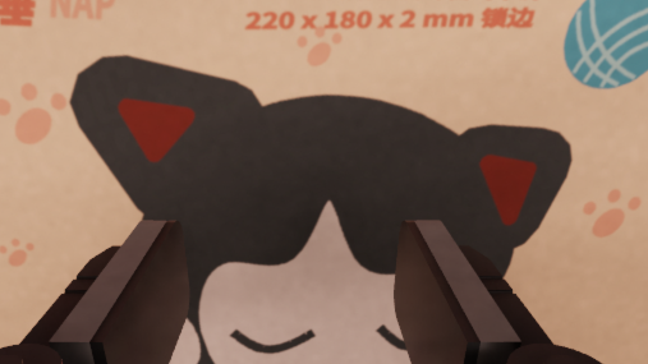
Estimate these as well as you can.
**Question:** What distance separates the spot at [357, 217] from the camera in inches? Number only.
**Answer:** 6.3

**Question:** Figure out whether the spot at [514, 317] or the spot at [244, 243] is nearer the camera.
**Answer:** spot at [514, 317]

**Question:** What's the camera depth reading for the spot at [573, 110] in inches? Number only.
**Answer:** 6.1

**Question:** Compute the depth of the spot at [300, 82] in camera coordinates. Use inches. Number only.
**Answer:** 5.9

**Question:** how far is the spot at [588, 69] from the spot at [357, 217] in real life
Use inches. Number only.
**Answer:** 3.4

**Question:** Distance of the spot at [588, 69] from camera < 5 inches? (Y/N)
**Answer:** N

